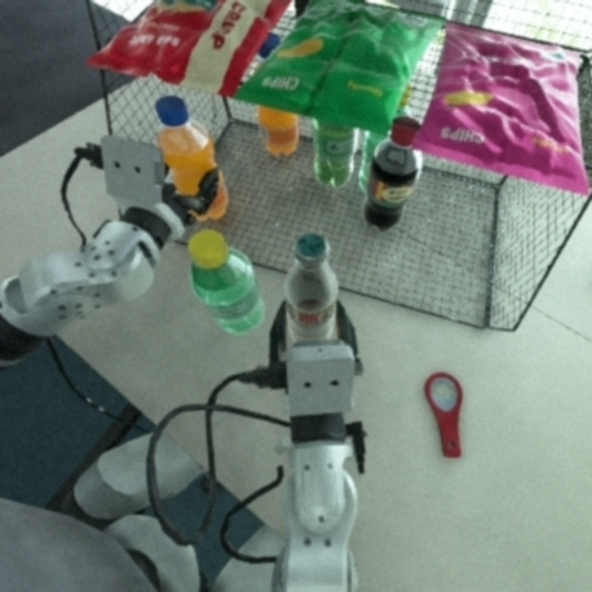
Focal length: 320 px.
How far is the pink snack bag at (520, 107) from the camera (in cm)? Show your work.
Physical size: about 13.4 cm
Opposite edges: (435, 85), (579, 123)
Size in the image = sqrt((579 - 435)^2 + (123 - 85)^2) = 149 px
Depth = focal length * physical size / size in the image = 320 * 13.4 / 149 = 28.8 cm
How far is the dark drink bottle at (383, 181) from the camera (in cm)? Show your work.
Physical size: about 6.1 cm
Opposite edges: (367, 175), (411, 193)
Size in the image = sqrt((411 - 367)^2 + (193 - 175)^2) = 48 px
Depth = focal length * physical size / size in the image = 320 * 6.1 / 48 = 40.7 cm
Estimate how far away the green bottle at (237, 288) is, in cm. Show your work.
Physical size: about 5.8 cm
Opposite edges: (202, 303), (257, 281)
Size in the image = sqrt((257 - 202)^2 + (303 - 281)^2) = 59 px
Depth = focal length * physical size / size in the image = 320 * 5.8 / 59 = 31.5 cm
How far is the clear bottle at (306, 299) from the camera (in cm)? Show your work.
Physical size: about 4.7 cm
Opposite edges: (285, 299), (335, 299)
Size in the image = 335 - 285 = 50 px
Depth = focal length * physical size / size in the image = 320 * 4.7 / 50 = 30.1 cm
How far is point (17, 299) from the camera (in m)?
0.299
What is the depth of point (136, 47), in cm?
30.3
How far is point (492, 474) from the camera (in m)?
0.366
